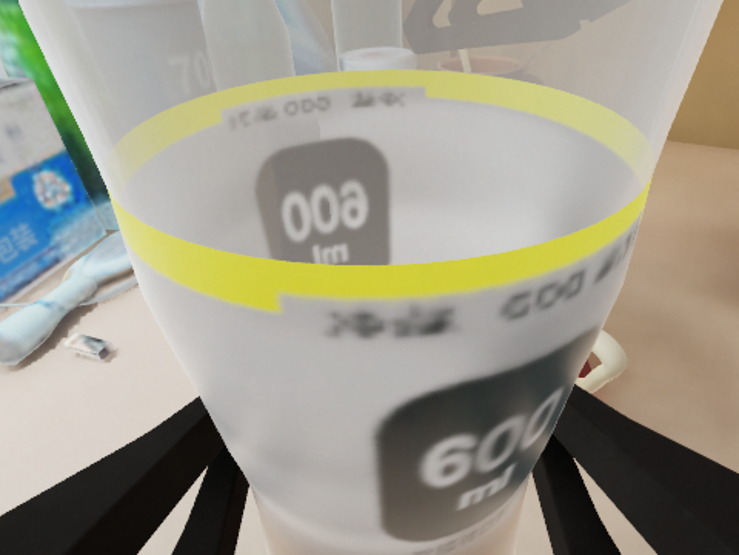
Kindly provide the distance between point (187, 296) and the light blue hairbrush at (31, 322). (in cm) 30.7 cm
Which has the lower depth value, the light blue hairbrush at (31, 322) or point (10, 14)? The light blue hairbrush at (31, 322)
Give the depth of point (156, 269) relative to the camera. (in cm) 4.6 cm
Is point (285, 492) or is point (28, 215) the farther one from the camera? Point (28, 215)
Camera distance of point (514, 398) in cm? 4.9 cm
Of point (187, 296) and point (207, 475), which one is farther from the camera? Point (207, 475)
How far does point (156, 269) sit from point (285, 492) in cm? 3.8 cm
